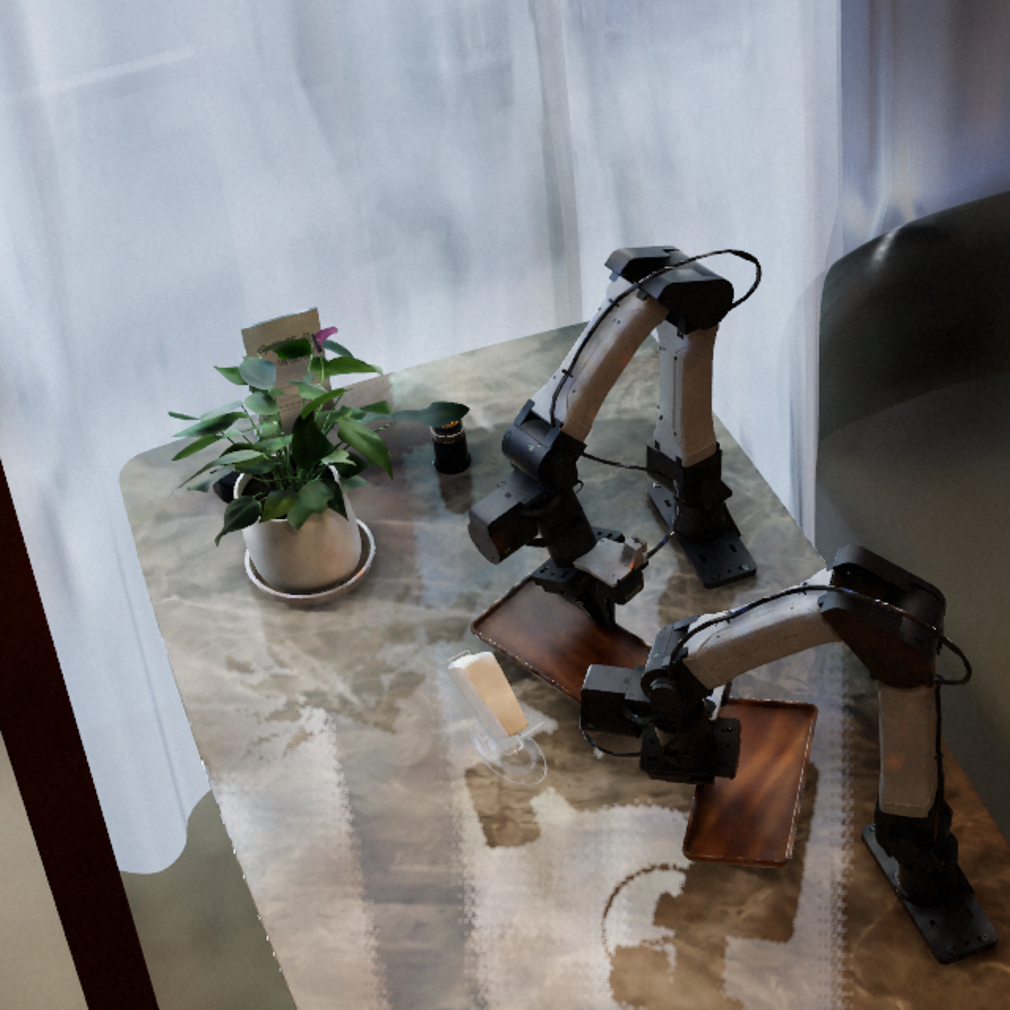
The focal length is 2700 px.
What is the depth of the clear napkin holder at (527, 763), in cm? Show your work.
Physical size ~ 14.2 cm
Opposite edges: (454, 686), (545, 772)
Size in the image = sqrt((545 - 454)**2 + (772 - 686)**2) = 125 px
Depth = focal length * physical size / size in the image = 2700 * 14.2 / 125 = 306.7 cm
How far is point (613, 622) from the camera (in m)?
3.156
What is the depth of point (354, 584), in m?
3.279
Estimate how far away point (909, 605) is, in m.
2.609
